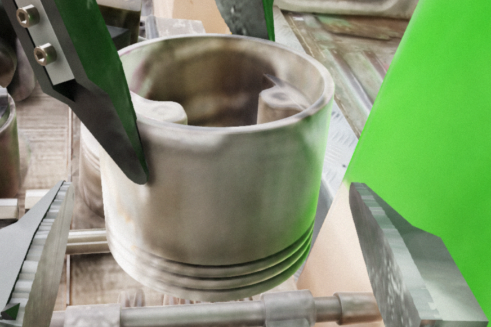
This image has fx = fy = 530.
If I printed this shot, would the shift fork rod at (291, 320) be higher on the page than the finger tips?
No.
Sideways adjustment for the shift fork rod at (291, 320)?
Right 0.044 meters.
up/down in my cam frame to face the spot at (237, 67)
Up.
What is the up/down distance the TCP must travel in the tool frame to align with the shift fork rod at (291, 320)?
Down 0.130 meters.
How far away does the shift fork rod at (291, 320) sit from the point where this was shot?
0.282 meters.
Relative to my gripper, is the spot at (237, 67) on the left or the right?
Right.
